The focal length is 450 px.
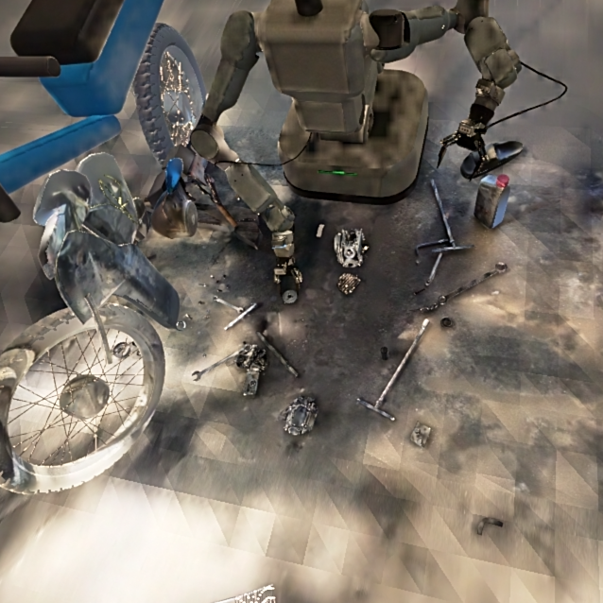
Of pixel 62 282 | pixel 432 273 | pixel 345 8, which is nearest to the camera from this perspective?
pixel 62 282

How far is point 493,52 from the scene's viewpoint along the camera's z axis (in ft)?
3.907

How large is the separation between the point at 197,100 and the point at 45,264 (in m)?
1.381

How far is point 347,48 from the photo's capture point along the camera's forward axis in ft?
4.104

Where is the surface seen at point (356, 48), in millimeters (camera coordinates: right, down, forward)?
(162, -700, 1259)

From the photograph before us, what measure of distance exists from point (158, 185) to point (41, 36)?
0.504 meters

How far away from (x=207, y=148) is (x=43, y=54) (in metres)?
0.479

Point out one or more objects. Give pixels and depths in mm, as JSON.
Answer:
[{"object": "motorcycle", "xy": [95, 13], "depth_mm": 1400}, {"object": "grey oil bottle", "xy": [493, 196], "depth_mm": 1588}]

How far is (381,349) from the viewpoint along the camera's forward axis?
1.534 m

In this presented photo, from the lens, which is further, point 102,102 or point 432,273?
point 432,273

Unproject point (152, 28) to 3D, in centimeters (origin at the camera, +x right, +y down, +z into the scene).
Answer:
(-51.6, -97.2, 172.7)

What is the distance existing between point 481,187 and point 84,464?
5.305ft

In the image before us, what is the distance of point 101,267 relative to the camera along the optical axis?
1220 mm

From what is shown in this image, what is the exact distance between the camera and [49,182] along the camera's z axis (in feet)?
3.571

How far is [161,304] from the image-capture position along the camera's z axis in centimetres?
144.4

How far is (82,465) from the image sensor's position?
1418 mm

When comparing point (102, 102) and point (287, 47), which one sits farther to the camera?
point (102, 102)

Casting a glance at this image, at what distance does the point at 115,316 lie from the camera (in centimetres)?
136.3
